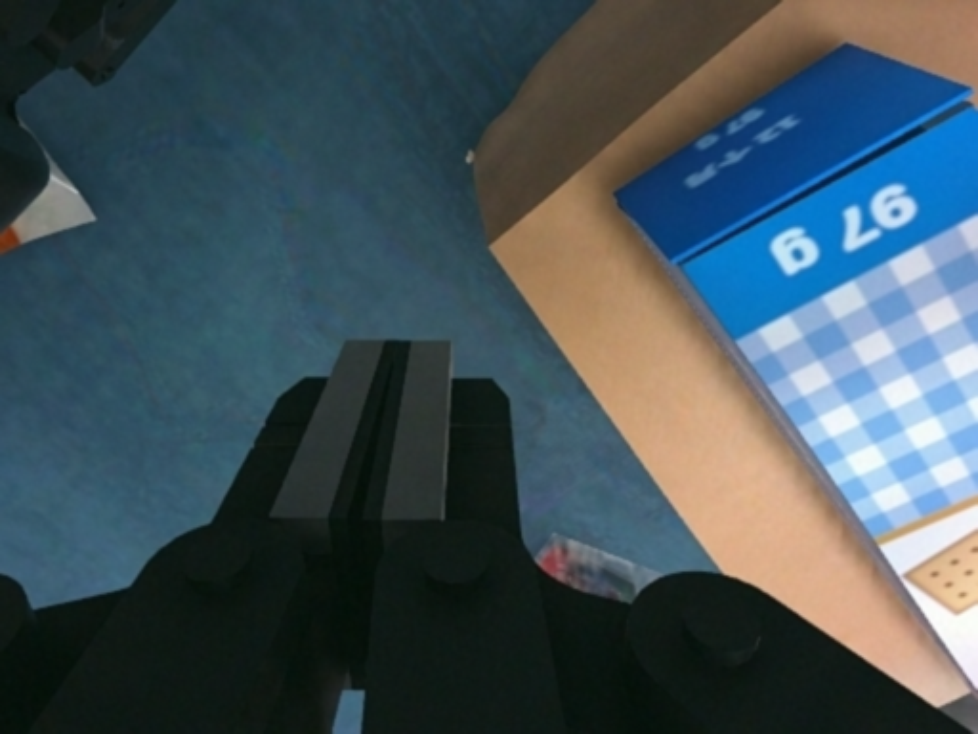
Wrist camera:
alignment offset from the gripper's centerline to the spot at pixel (x=690, y=115) (mm) = 55 right, 25 up
required lateral move for the spot at pixel (x=665, y=398) = right
fingertips to the spot at pixel (x=881, y=647) (mm) = 139 right, 140 down, 83 forward
remaining stroke from the jaw tips to the spot at pixel (x=690, y=115) (mm) = 87
end effector to the spot at pixel (x=665, y=398) axial (mm) = 85
